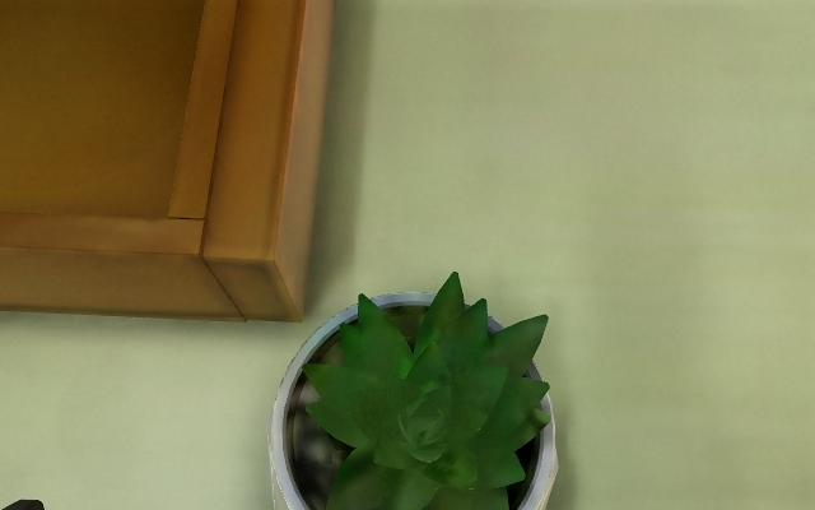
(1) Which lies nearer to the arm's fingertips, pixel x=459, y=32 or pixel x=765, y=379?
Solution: Pixel x=765, y=379
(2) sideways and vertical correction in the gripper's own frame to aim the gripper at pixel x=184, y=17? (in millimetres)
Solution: Left by 68 mm, up by 51 mm
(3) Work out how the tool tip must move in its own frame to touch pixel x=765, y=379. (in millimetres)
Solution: Right by 92 mm, down by 29 mm, forward by 85 mm
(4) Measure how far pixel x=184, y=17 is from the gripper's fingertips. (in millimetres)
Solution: Roughly 178 mm
